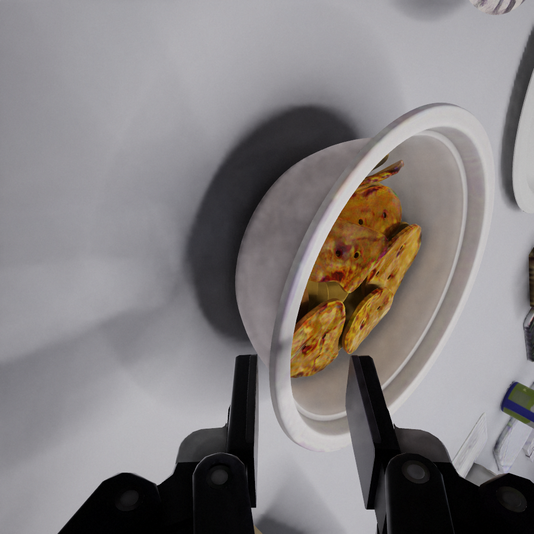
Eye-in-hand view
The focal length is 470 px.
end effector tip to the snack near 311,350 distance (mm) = 68
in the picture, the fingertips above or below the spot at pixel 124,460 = above
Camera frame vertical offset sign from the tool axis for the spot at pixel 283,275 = up
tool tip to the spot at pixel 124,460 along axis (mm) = 27
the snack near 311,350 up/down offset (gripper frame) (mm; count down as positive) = 37
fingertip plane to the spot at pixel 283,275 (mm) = 31
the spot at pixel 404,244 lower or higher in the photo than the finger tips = higher
